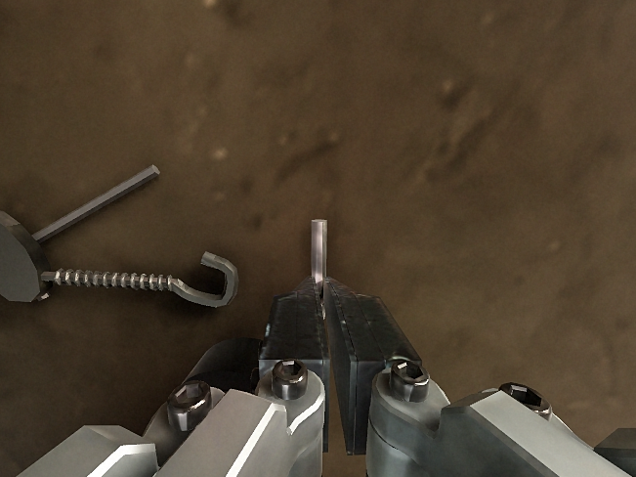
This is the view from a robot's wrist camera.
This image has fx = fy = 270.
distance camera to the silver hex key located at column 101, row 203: 9.8 centimeters
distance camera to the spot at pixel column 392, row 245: 11.4 centimeters
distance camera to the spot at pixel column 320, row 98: 9.9 centimeters
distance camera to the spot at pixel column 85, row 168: 9.8 centimeters
